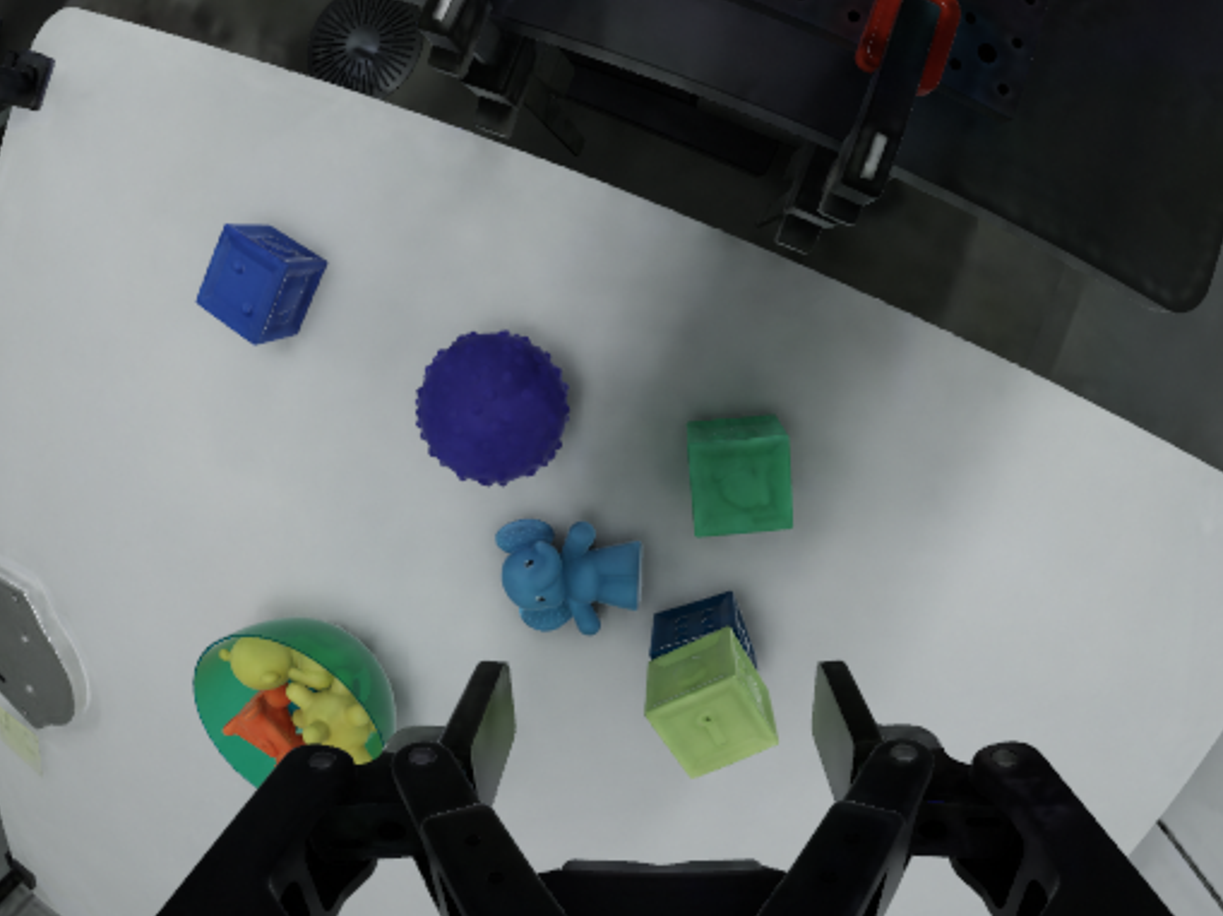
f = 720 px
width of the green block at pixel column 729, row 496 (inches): 2.1
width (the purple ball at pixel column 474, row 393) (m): 0.080
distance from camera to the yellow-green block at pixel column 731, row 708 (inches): 13.4
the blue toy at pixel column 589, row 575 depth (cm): 41.5
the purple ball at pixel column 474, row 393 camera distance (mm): 346
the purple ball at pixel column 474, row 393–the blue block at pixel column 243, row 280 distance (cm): 16.8
